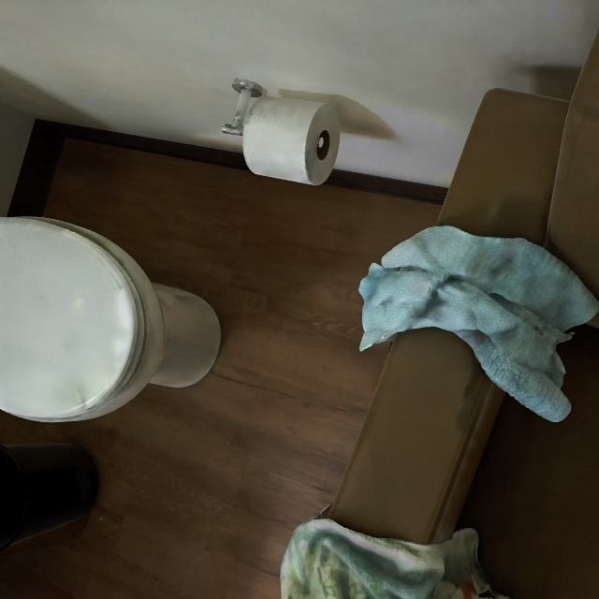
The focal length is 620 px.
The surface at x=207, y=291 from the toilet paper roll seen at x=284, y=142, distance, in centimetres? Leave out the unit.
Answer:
71.4
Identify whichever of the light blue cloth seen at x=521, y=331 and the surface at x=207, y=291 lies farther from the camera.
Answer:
surface at x=207, y=291
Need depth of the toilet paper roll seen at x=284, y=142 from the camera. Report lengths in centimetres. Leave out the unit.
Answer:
88.7
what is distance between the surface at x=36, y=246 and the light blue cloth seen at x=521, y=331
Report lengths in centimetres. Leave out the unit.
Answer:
92.0
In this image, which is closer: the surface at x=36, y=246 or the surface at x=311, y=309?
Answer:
surface at x=36, y=246
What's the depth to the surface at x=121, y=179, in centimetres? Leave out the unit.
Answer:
168.8
